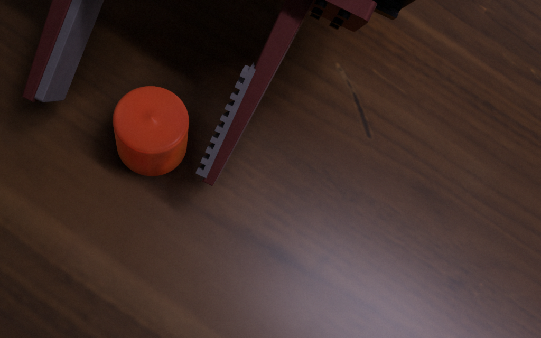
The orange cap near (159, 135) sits 0.188 meters from the camera.
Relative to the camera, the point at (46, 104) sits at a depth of 0.209 meters.
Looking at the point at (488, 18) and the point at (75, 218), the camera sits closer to the point at (75, 218).
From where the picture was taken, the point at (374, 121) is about 0.235 meters away.
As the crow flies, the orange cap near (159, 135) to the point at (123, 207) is 0.034 meters.
